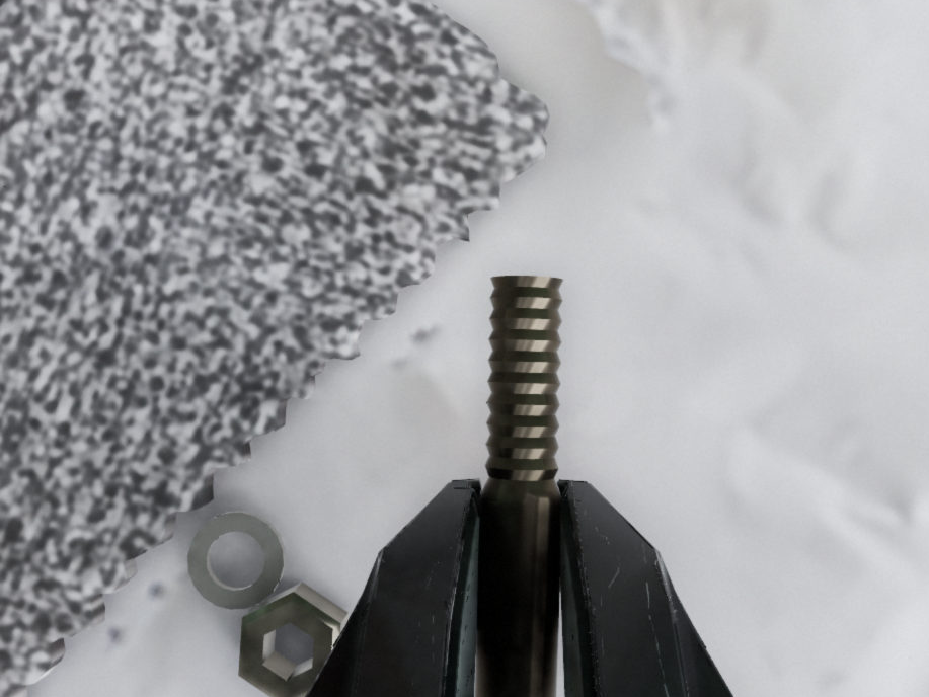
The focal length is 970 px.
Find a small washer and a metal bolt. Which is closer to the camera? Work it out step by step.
Small washer: pixel (211, 584), depth ≈ 13.2 cm
Metal bolt: pixel (515, 661), depth ≈ 10.3 cm
Compare the depths: 10.3 < 13.2
Answer: metal bolt
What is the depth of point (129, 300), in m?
0.13
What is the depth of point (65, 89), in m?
0.13
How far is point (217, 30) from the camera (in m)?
0.13
